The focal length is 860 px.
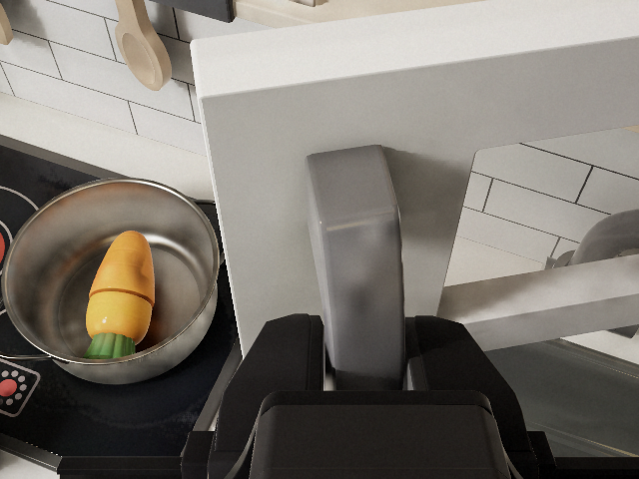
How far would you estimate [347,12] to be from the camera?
299mm

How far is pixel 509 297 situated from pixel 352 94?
0.347 feet

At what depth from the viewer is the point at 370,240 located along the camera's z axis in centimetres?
13.4

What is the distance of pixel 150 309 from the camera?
503 millimetres

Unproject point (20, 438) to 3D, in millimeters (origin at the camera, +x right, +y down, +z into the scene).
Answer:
(-169, 112, 488)

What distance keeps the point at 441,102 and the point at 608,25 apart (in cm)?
2.7

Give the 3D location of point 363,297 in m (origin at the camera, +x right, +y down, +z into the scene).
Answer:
(0.007, 0.010, 0.139)

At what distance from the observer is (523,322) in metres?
0.220

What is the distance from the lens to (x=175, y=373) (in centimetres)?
50.7

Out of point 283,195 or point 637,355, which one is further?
point 637,355

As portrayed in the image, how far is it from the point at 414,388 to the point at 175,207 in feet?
1.298

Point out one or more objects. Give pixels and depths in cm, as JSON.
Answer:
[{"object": "wooden spoon", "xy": [141, 52], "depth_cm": 49.4}, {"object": "orange toy carrot", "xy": [128, 320], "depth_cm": 48.7}]

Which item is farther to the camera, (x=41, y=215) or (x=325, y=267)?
(x=41, y=215)

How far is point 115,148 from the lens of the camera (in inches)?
23.58

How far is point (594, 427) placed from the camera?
0.546 meters

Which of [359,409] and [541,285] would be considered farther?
[541,285]

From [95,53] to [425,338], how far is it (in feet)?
1.442

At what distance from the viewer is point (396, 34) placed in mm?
127
